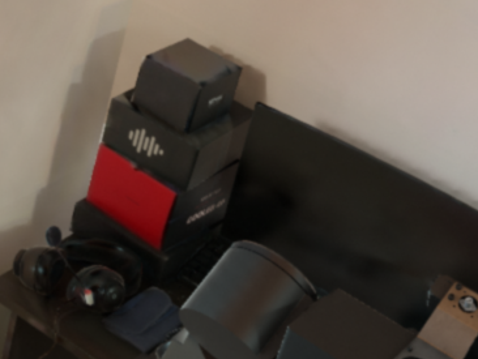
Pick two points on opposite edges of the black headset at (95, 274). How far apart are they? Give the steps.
Real size ≈ 22.9 cm
Endpoints: (17, 254), (139, 286)
Apparent size = sqrt((139 - 17)^2 + (286 - 254)^2) = 126 px
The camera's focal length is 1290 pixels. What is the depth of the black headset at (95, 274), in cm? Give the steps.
Depth = focal length * real size / apparent size = 1290 * 22.9 / 126 = 234.5 cm
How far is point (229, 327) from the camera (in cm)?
135.9
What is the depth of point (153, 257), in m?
2.405
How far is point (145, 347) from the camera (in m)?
2.259
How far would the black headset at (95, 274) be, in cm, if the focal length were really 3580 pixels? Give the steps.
Depth = focal length * real size / apparent size = 3580 * 22.9 / 126 = 650.7 cm
